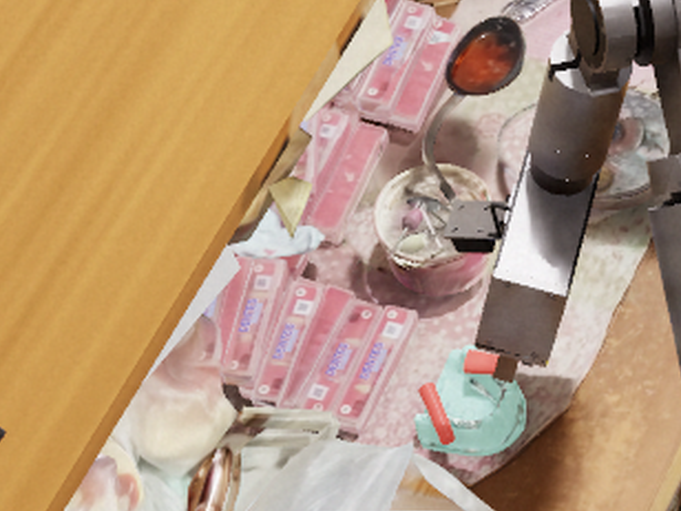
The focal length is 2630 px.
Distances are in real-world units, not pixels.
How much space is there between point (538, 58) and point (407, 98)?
97 millimetres

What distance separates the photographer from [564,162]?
4.641 feet

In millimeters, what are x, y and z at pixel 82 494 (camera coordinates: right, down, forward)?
(-155, 144, 1581)

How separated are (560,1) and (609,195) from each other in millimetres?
196

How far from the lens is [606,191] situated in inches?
67.71

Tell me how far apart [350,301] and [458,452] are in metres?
0.134

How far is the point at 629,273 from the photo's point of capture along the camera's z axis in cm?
171.7

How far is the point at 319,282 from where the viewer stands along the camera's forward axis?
1.752m

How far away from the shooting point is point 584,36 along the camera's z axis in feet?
4.408

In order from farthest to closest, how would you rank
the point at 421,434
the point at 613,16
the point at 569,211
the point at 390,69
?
the point at 390,69
the point at 421,434
the point at 569,211
the point at 613,16

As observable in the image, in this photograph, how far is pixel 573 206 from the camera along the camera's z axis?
1445 millimetres

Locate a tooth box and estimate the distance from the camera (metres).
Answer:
(270,374), 1.682 metres

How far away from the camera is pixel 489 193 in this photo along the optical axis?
5.628ft

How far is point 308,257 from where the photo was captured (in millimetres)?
1761

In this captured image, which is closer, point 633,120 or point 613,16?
point 613,16

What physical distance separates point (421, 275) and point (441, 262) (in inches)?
0.96

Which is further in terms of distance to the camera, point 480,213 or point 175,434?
point 175,434

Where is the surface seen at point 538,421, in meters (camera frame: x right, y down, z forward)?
(0.124, 0.104, 1.662)
